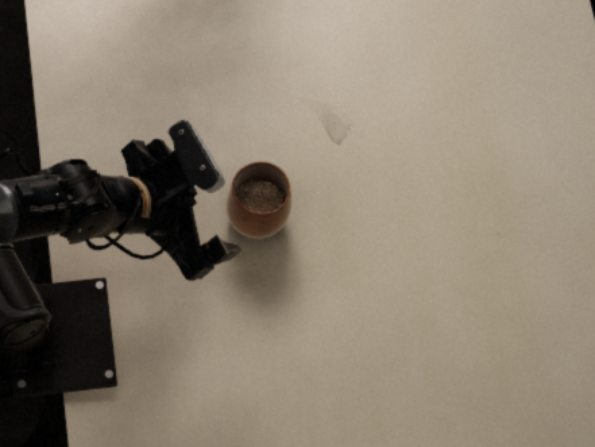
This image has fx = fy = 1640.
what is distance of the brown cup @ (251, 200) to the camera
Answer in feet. 6.1 ft
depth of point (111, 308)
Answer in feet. 6.0 ft
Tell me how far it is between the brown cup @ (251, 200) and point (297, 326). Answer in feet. 0.5 ft
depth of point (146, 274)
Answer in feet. 6.1 ft
